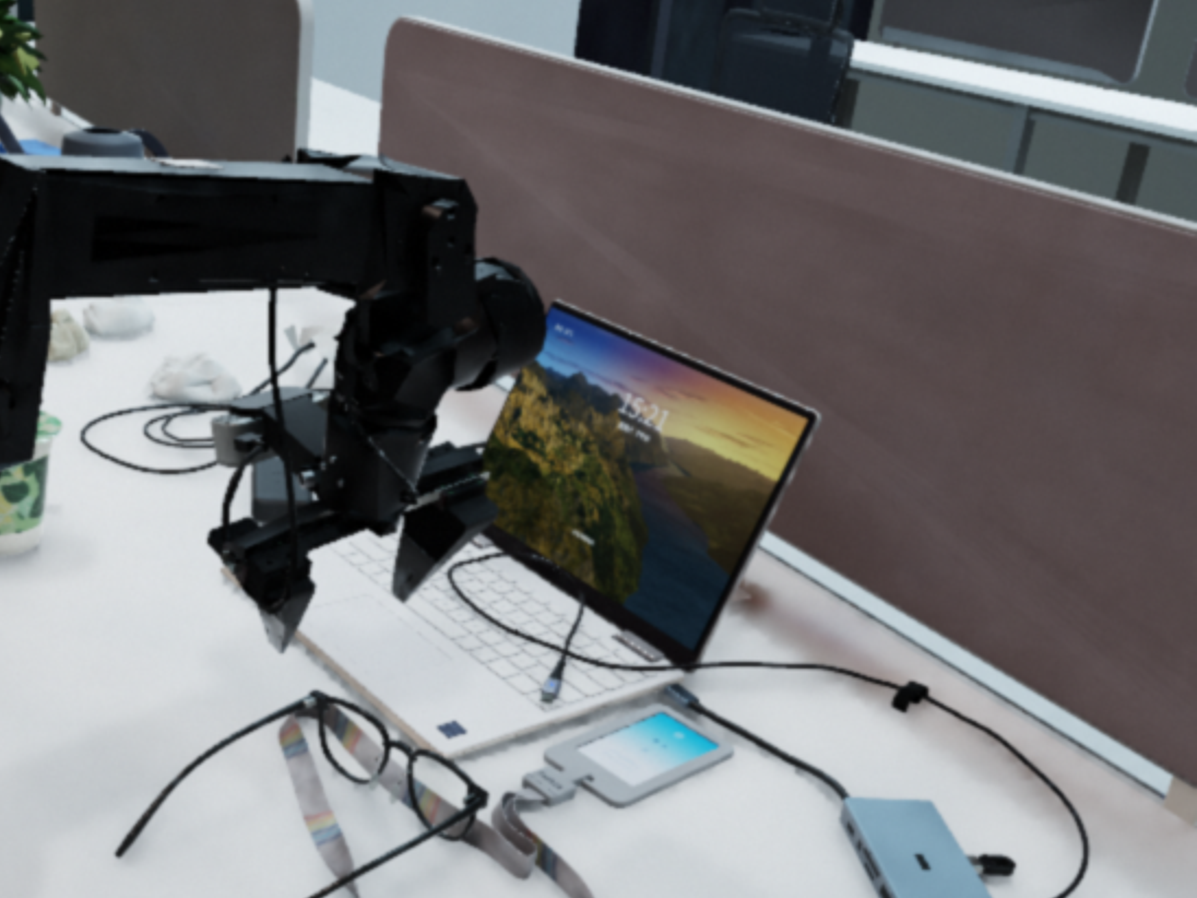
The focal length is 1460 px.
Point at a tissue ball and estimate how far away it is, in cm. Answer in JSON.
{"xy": [215, 383], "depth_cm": 144.9}
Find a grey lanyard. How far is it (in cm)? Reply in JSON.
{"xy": [595, 765], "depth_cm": 90.3}
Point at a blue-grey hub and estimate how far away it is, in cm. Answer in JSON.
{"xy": [898, 840], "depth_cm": 84.1}
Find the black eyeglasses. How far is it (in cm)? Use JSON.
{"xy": [427, 774], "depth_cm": 82.4}
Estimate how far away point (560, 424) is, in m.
1.153
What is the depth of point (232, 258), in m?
0.596
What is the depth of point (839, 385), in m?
1.129
